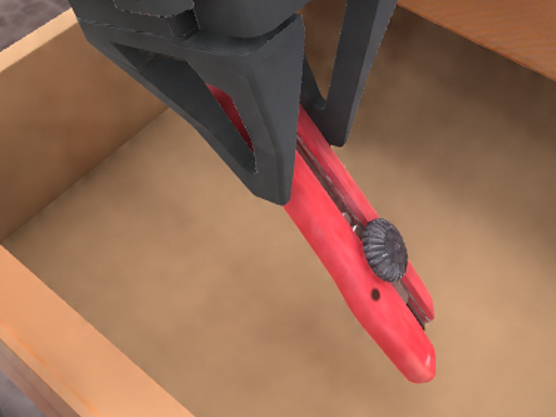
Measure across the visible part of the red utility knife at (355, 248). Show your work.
Real size ~ 2.9 cm
Edge pixels: (325, 268), (393, 224)
Size in the image = sqrt((393 - 325)**2 + (268 - 224)**2) = 81 px
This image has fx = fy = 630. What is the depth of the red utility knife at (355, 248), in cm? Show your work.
Depth = focal length * real size / size in the image = 630 * 2.9 / 81 = 22.6 cm
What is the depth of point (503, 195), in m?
0.328
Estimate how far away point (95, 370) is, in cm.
16.2
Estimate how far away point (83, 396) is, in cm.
15.8
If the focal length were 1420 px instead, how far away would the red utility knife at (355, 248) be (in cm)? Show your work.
Depth = focal length * real size / size in the image = 1420 * 2.9 / 81 = 50.8 cm
